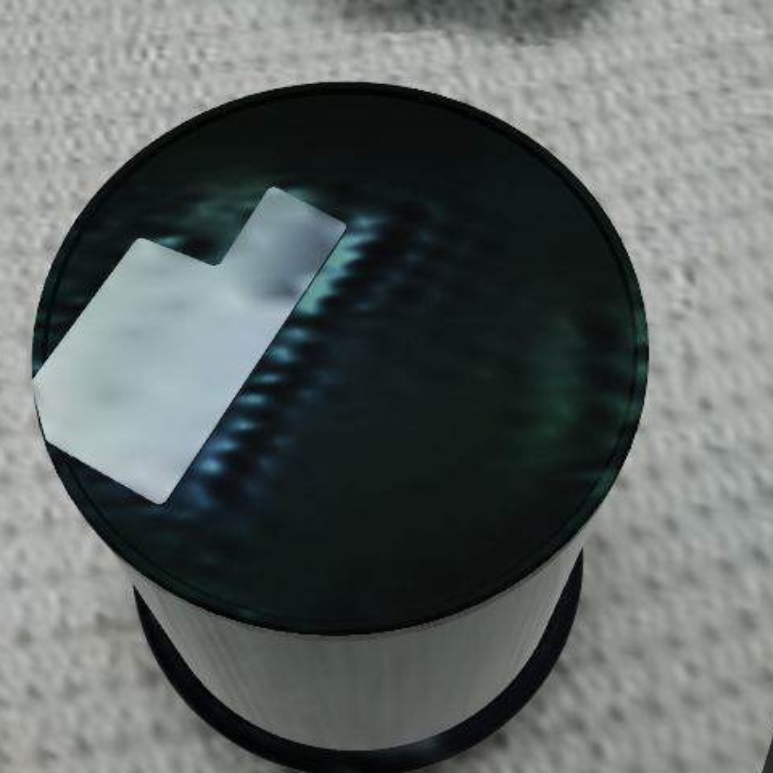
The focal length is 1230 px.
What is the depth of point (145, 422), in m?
0.156
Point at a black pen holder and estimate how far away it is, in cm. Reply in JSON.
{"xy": [367, 569], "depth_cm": 14.9}
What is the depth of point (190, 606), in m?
0.149
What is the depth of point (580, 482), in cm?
15.3
